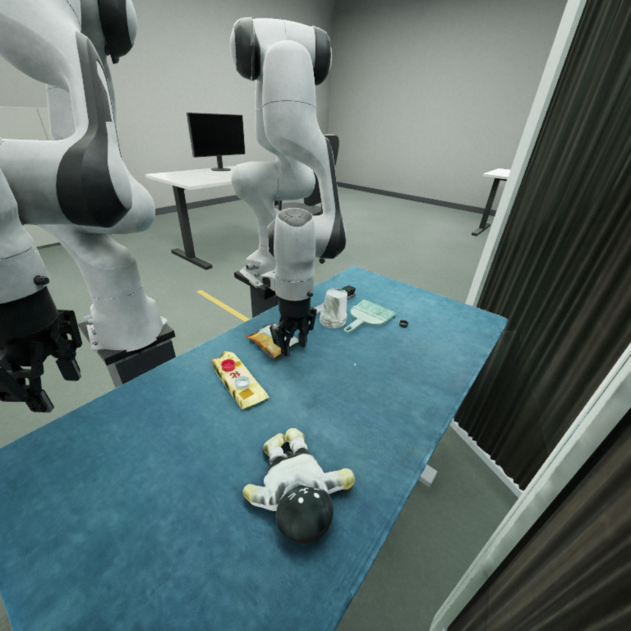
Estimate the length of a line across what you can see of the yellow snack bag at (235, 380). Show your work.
Real size ≈ 6.0 cm
Edge pixels: (226, 388), (248, 371)
Size in pixels = √((248 − 226)² + (388 − 371)²) = 28 px
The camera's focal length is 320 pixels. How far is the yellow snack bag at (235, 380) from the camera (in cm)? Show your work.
Distance from the camera = focal length × real size ÷ size in pixels = 320 × 6.0 ÷ 28 = 68.6 cm
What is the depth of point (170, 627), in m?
0.38
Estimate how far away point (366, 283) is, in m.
1.19
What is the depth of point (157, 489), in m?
0.51
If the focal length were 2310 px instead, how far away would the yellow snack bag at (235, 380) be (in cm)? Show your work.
Distance from the camera = focal length × real size ÷ size in pixels = 2310 × 6.0 ÷ 28 = 495.0 cm
